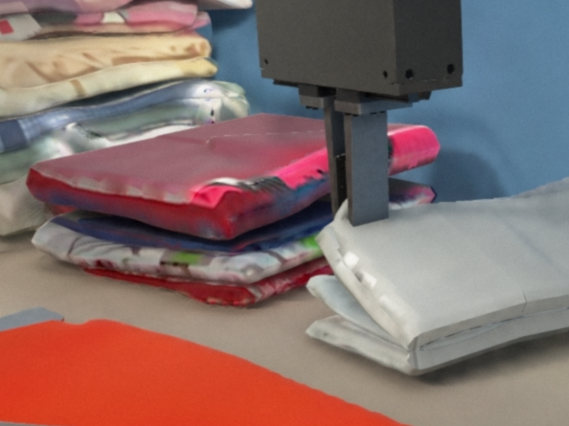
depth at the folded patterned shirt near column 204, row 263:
75.8 centimetres
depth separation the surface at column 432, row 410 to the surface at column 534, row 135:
31.0 centimetres
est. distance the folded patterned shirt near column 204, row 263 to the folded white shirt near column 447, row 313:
21.6 centimetres
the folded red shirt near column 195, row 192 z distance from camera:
74.4 centimetres
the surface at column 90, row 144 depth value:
94.3 centimetres
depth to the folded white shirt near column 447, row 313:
59.7 centimetres
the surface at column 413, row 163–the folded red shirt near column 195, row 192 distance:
20.4 centimetres
